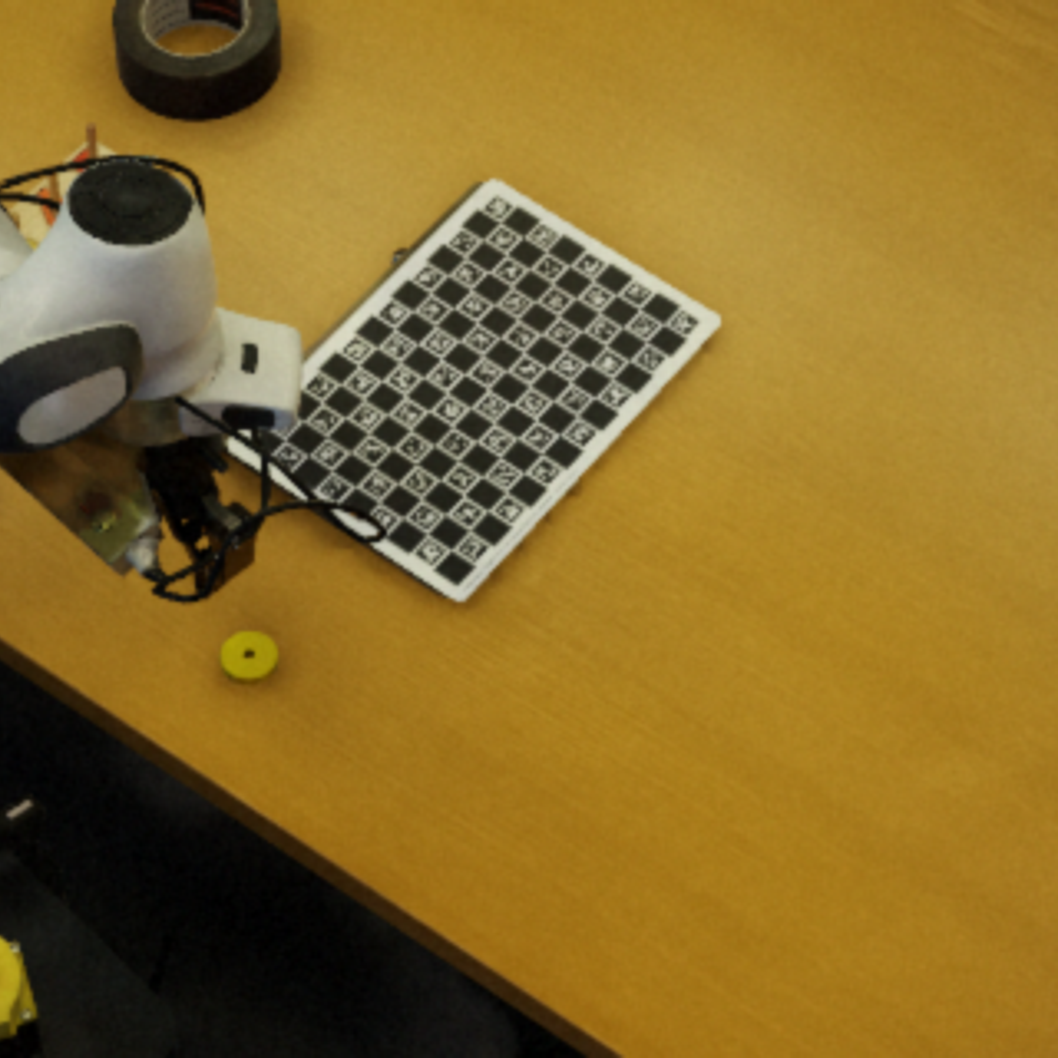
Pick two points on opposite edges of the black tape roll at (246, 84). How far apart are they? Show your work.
Real size ≈ 11.9 cm
Opposite edges: (115, 61), (280, 61)
Size in pixels = 280 - 115 = 165 px
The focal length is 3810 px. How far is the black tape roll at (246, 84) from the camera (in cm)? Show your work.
Depth = focal length × real size / size in pixels = 3810 × 11.9 / 165 = 274.8 cm
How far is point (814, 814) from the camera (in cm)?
239.1
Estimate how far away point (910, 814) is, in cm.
238.9
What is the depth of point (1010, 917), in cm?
234.3
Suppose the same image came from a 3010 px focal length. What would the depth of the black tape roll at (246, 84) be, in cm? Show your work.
Depth = focal length × real size / size in pixels = 3010 × 11.9 / 165 = 217.1 cm
